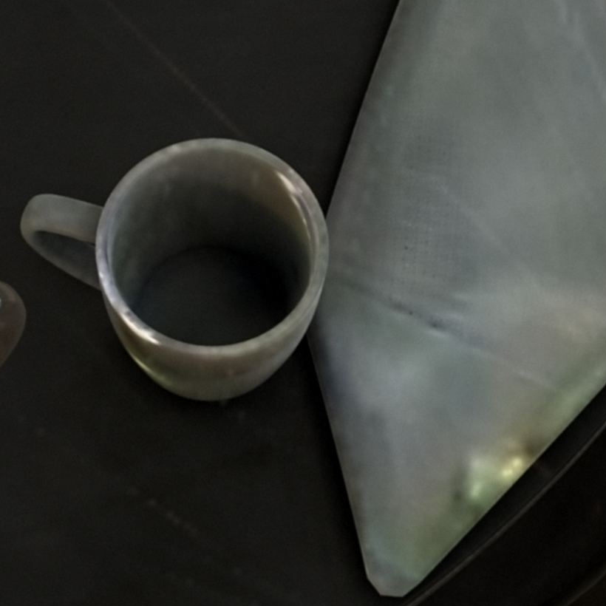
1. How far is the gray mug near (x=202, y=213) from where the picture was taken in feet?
4.7
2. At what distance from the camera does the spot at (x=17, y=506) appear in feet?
4.7
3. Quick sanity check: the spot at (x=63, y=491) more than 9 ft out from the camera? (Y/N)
N
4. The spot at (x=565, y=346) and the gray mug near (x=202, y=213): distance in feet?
0.5
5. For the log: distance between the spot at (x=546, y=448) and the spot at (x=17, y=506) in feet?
0.7
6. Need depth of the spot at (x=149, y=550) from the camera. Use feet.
4.7
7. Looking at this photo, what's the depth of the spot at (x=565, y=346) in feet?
4.7
